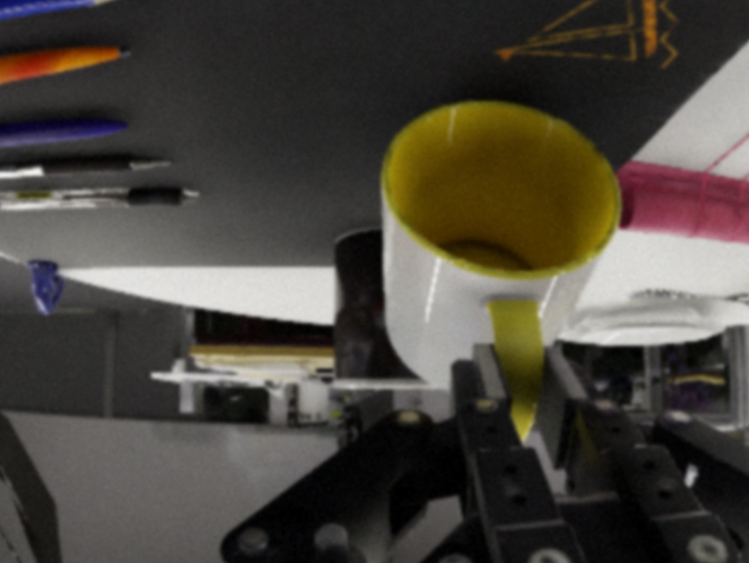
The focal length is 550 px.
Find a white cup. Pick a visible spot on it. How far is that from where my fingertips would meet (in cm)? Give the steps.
Where the fingertips would meet: at (511, 371), depth ≈ 17.3 cm
White cup: at (462, 232), depth ≈ 26.4 cm
Forward = object depth − fingertip depth = 26.4 − 17.3 = 9.1 cm
Right of the fingertips ≈ -1.2 cm
Down from the fingertips ≈ -6.0 cm
Distance = √(forward² + right² + down²) = √(9.1² + (-1.2)² + (-6.0)²) = 11.0 cm
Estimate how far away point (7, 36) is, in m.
0.124
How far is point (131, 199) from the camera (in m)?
0.256
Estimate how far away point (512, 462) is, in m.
0.099
